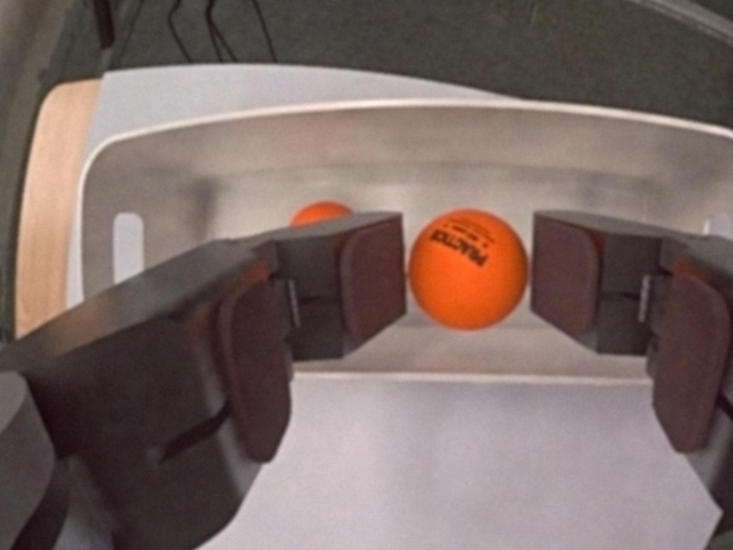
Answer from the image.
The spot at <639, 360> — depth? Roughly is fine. Around 15 cm
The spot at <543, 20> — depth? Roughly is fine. Around 84 cm
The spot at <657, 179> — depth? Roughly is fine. Around 19 cm
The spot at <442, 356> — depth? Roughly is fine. Around 16 cm
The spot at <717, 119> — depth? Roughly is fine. Around 77 cm
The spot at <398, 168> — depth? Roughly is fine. Around 23 cm
